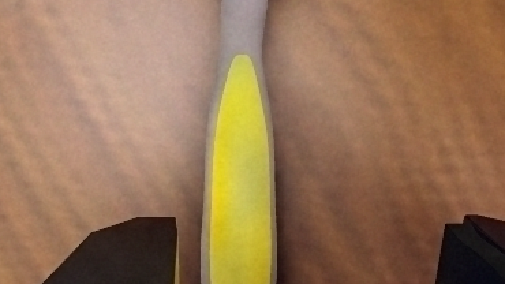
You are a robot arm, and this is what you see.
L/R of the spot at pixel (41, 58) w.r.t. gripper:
left
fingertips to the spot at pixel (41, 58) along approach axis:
5.8 cm
